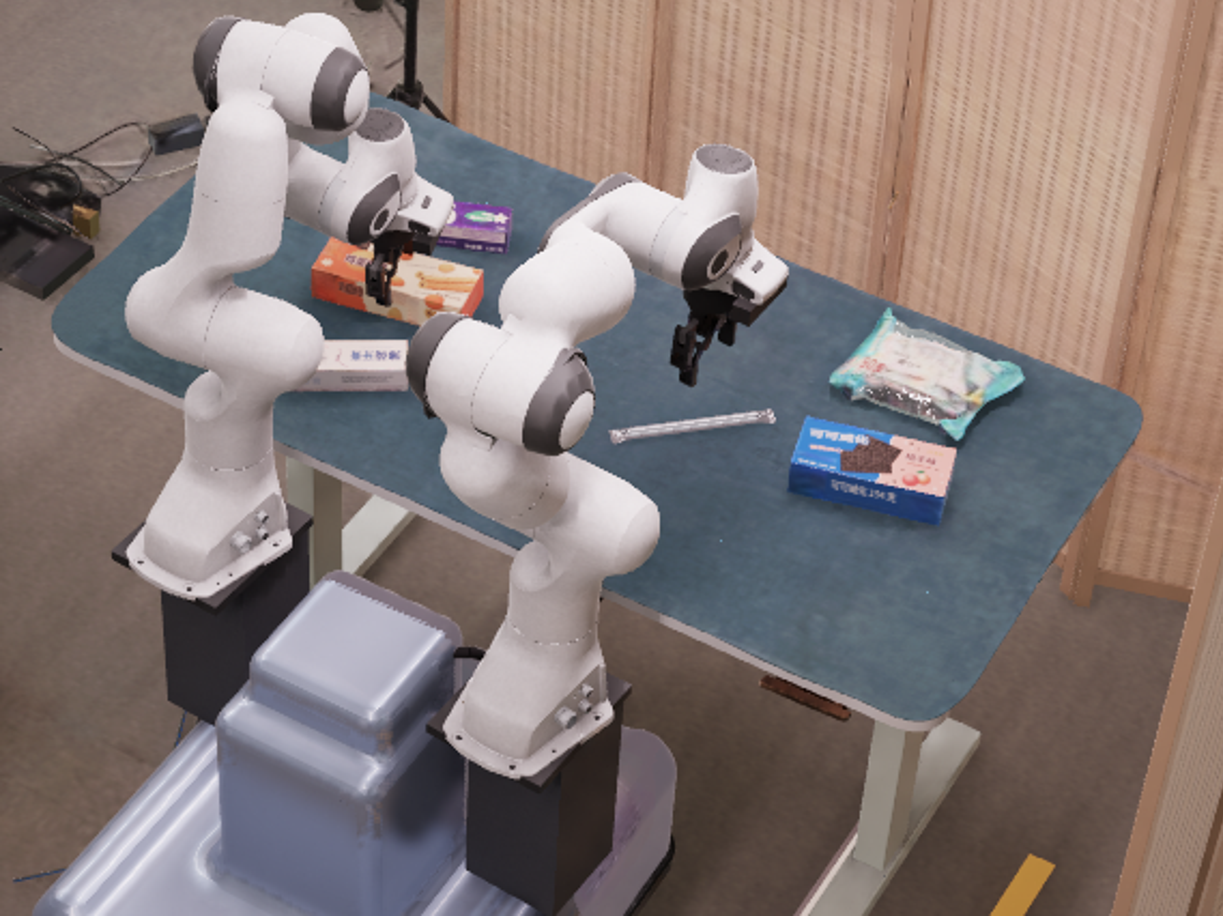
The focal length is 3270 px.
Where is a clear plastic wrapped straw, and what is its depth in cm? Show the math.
Location: (744, 420)
Endpoints: (610, 436), (773, 415)
Size in pixels = √((773 − 610)² + (436 − 415)²) = 164 px
Physical size ≈ 22.9 cm
Depth = focal length × physical size ÷ size in pixels = 3270 × 22.9 ÷ 164 = 456.6 cm
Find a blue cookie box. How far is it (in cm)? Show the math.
Location: (895, 469)
Endpoints: (793, 453), (949, 488)
Size in pixels = √((949 − 793)² + (488 − 453)²) = 160 px
Physical size ≈ 21.3 cm
Depth = focal length × physical size ÷ size in pixels = 3270 × 21.3 ÷ 160 = 435.3 cm
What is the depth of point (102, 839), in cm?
431.5
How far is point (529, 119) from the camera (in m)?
5.736
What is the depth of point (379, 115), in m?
4.333
